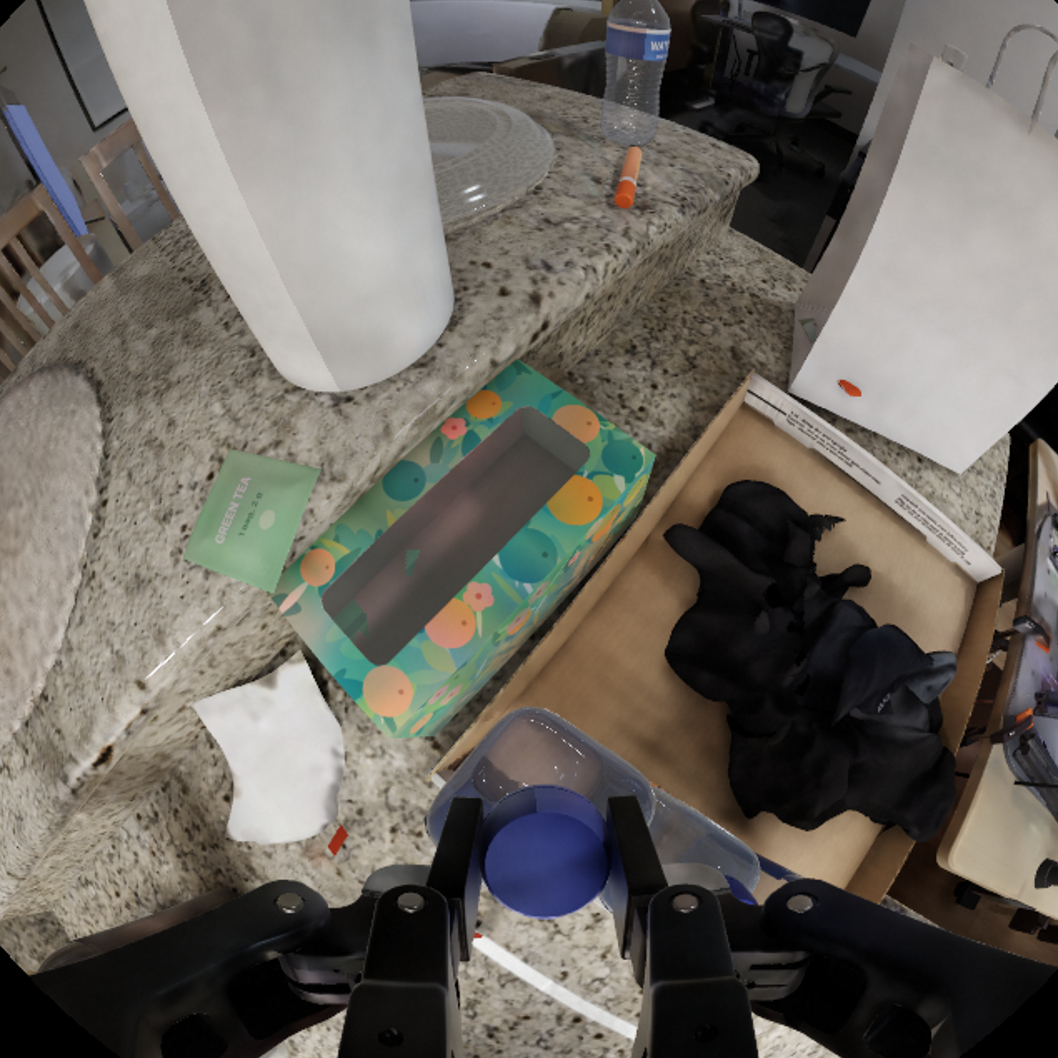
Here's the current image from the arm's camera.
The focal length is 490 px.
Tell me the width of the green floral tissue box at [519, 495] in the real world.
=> Approx. 13.9 cm
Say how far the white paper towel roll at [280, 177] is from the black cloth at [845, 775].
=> Approx. 44.9 cm
